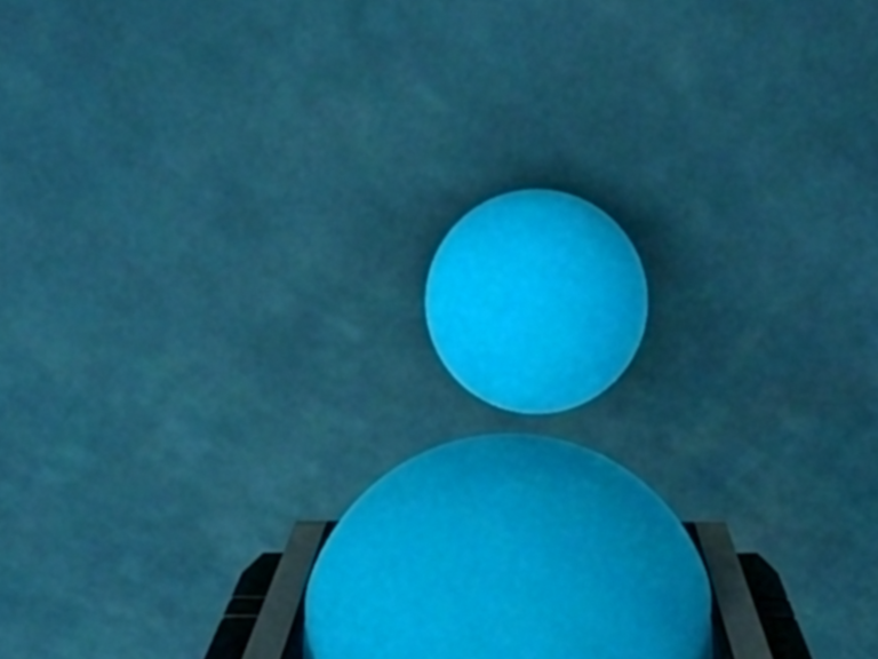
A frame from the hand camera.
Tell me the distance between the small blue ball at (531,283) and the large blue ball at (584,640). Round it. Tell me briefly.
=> Straight line: 9 centimetres.
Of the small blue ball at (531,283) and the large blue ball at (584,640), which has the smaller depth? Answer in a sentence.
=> The closer one is the large blue ball.
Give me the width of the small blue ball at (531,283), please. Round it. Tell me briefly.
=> Around 5 centimetres across.
